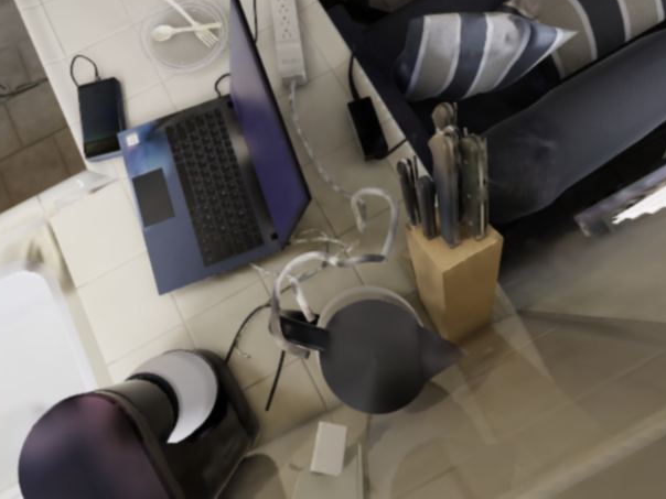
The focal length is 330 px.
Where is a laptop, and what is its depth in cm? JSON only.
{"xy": [215, 206], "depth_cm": 59.9}
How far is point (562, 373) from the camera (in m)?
0.307
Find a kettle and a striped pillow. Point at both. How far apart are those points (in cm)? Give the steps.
Kettle: at (393, 359), depth ≈ 35.1 cm
Striped pillow: at (422, 73), depth ≈ 88.7 cm
Offset across the image ≈ 58.1 cm
Depth offset = 88.7 - 35.1 = 53.6 cm
Distance = √(offset across the image² + depth offset²) = √(58.1² + 53.6²) = 79.0 cm
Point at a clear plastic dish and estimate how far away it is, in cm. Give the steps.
Pixel: (172, 57)
Edges: (153, 63), (214, 2)
Apparent size = √((214 - 153)² + (63 - 2)²) = 86 px
Physical size ≈ 18.0 cm
Depth = focal length × physical size / apparent size = 330 × 18.0 / 86 = 69.1 cm
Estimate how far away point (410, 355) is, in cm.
35.4
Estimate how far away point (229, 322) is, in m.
0.590
